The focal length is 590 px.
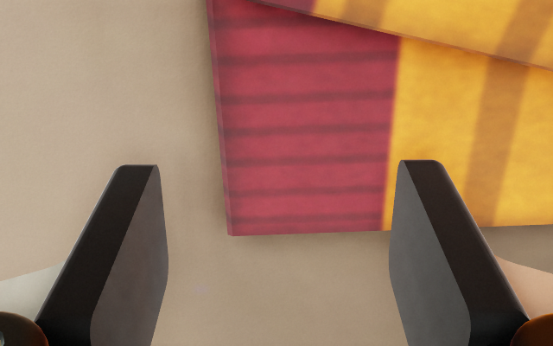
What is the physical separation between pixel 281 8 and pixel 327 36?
0.033ft

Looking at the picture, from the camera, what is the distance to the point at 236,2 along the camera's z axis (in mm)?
95

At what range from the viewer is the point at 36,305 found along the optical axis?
64mm

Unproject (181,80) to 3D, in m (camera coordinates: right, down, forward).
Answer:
(-0.017, -0.017, 0.108)

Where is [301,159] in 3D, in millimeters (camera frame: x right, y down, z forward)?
(5, -3, 112)

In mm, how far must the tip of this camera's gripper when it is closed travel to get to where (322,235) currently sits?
37

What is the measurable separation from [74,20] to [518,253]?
0.106 metres

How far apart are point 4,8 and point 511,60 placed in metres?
0.086

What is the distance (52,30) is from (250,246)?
0.197 feet

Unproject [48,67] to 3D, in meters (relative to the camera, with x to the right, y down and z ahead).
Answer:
(-0.041, -0.019, 0.106)

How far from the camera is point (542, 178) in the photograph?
0.382 ft

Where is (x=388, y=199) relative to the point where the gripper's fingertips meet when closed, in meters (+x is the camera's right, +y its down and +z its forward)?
(0.022, -0.001, 0.023)

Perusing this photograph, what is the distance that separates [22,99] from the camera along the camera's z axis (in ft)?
0.358

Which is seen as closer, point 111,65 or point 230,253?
point 111,65

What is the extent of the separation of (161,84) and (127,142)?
1.5 centimetres

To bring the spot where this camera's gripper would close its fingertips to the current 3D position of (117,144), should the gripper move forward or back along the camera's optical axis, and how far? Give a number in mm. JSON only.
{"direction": "forward", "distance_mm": 20}

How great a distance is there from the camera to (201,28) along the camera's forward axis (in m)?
0.102

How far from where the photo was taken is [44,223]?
126 millimetres

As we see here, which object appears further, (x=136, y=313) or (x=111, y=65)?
(x=111, y=65)

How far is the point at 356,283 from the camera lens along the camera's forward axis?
139mm

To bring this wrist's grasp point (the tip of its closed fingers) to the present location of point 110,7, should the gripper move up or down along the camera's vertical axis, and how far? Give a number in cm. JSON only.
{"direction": "up", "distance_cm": 3.4}

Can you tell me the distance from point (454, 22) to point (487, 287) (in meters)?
0.049

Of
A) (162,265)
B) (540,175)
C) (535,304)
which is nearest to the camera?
(535,304)

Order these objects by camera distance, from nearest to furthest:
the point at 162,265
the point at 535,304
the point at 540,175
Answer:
the point at 535,304 < the point at 162,265 < the point at 540,175

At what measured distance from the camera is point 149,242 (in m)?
0.084

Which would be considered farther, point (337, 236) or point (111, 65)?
point (337, 236)

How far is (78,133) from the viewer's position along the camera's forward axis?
114mm
